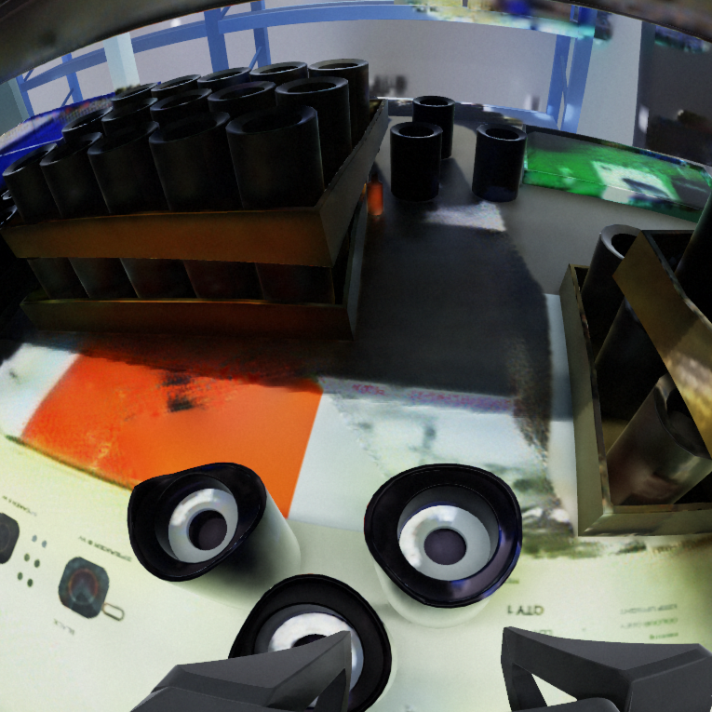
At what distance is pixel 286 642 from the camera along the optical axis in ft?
0.716

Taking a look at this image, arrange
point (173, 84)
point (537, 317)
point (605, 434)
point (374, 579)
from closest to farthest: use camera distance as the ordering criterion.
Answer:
1. point (374, 579)
2. point (605, 434)
3. point (537, 317)
4. point (173, 84)

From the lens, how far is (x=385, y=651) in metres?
0.191

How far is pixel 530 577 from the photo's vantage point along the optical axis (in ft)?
0.997

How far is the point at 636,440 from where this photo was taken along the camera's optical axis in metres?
0.286

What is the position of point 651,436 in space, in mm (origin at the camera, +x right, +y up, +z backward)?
(215, -61, -264)

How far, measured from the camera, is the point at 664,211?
0.648m

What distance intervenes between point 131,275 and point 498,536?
1.565 ft

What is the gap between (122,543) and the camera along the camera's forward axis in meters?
0.348

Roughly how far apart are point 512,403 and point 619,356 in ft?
0.391

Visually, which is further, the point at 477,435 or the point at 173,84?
the point at 173,84

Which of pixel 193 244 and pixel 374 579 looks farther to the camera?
pixel 193 244

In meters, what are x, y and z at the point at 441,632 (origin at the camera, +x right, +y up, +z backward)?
(0.061, -0.215, -0.285)

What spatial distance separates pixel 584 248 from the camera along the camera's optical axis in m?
0.583

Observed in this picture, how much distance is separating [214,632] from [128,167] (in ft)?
1.434

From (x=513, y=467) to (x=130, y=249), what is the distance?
45.1cm

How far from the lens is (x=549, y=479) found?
35.9 centimetres
